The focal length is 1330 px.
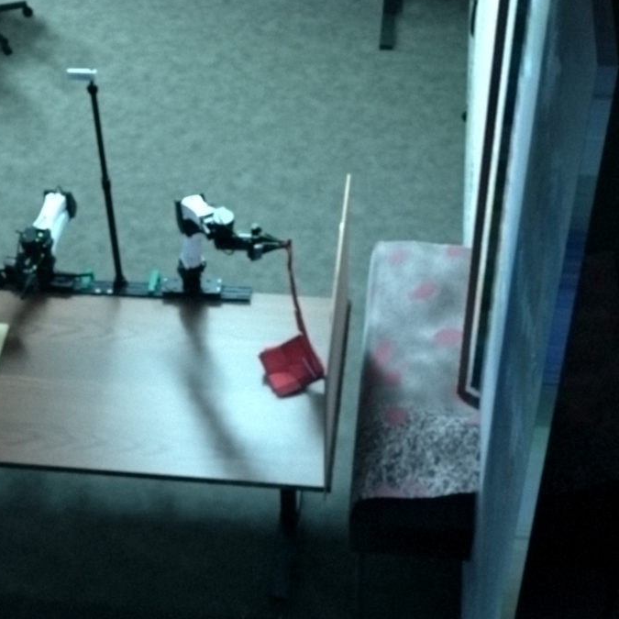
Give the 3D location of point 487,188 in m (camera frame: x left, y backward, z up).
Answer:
(-0.496, -3.713, 0.337)

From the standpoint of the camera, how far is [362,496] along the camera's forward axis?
403.1 cm

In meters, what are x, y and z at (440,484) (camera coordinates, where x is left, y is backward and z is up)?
(-0.394, -4.004, -0.526)

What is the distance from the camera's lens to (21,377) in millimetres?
4280

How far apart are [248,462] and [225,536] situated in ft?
2.600

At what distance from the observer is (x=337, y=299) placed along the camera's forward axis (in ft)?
12.835

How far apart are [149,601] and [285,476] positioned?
88.1 cm

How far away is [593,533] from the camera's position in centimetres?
408.3

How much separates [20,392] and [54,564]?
29.72 inches

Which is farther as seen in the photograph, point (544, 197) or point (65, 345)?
point (65, 345)

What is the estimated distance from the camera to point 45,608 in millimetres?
4529

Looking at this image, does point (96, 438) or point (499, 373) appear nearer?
point (499, 373)

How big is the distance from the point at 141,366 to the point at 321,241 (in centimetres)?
170.6

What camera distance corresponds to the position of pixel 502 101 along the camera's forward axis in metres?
3.629

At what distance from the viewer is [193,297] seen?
4518mm

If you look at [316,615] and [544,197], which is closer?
[544,197]

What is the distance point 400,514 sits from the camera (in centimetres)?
413.5

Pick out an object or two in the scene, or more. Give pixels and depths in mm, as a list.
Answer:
- red folded cloth (307, 368): 4212 mm
